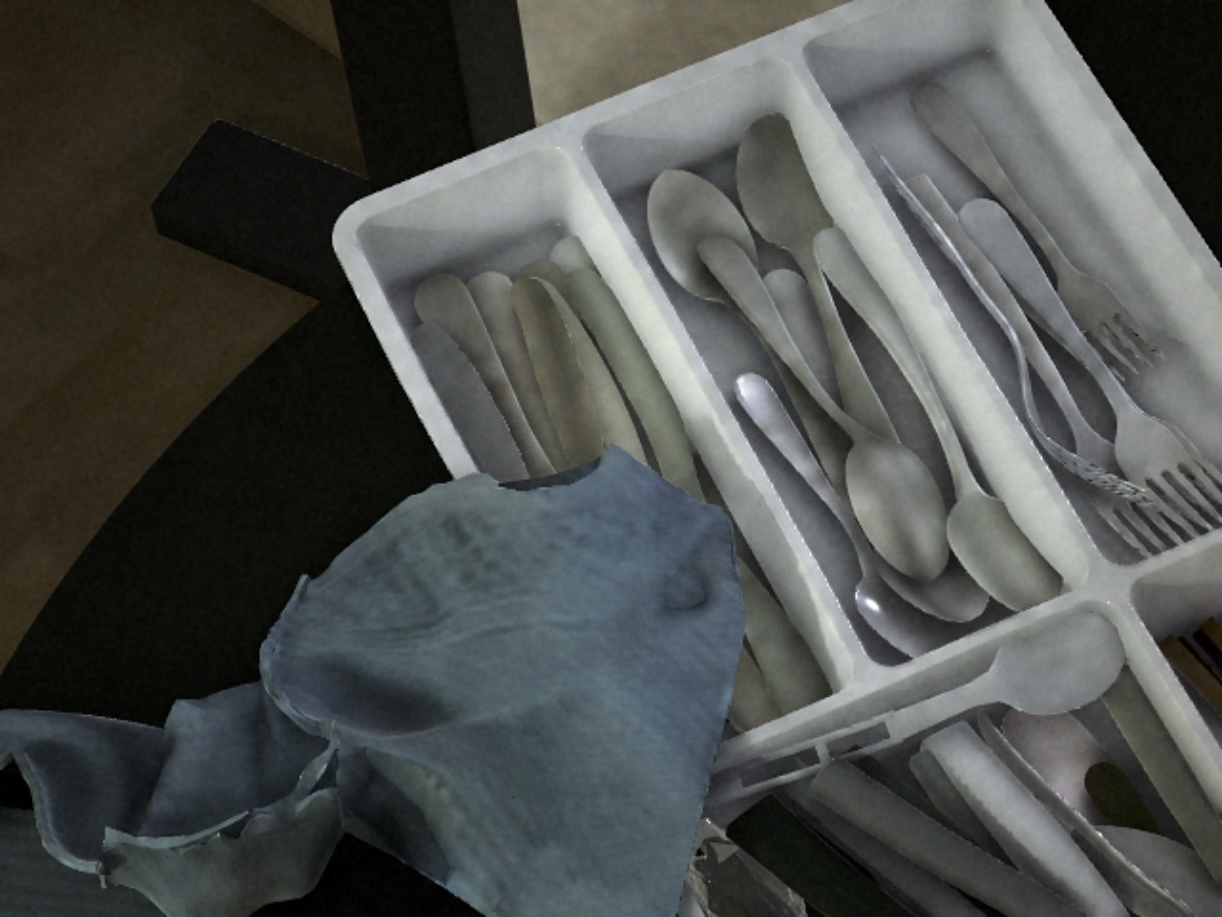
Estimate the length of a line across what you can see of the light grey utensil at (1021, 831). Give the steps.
Real size ≈ 2.1 cm
Edges: (1002, 848), (1048, 810)
Size in the image = √((1048 - 1002)² + (848 - 810)²) = 60 px
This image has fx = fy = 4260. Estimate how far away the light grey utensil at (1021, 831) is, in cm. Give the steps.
Distance = focal length · real size / size in the image = 4260 · 2.1 / 60 = 149.1 cm
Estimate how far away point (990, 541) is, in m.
1.56
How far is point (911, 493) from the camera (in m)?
1.55
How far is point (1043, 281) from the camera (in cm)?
161.7
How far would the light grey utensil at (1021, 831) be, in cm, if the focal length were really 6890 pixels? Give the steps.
Distance = focal length · real size / size in the image = 6890 · 2.1 / 60 = 241.2 cm
